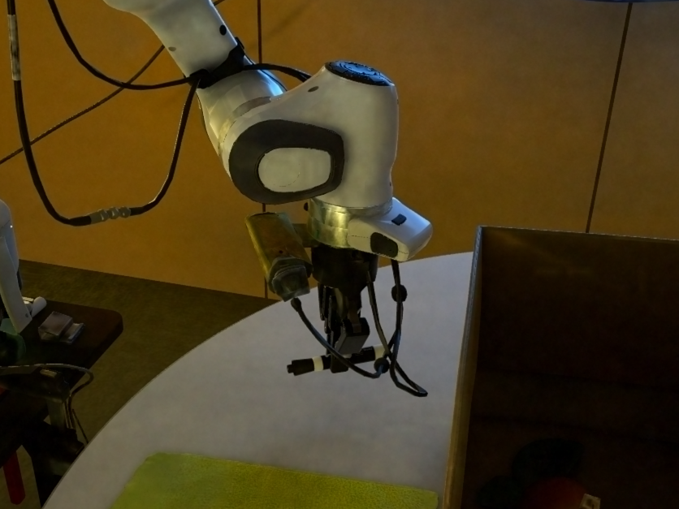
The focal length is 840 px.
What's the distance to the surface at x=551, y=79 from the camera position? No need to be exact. 205 cm.
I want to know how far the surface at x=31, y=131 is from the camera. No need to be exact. 251 cm.
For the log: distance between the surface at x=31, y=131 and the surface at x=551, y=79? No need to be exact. 150 cm.
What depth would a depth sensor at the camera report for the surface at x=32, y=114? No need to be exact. 248 cm.
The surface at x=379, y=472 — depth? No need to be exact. 91 cm.
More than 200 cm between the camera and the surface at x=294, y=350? No.
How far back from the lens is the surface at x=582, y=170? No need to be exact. 213 cm.
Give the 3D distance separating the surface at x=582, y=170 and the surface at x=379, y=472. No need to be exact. 143 cm.
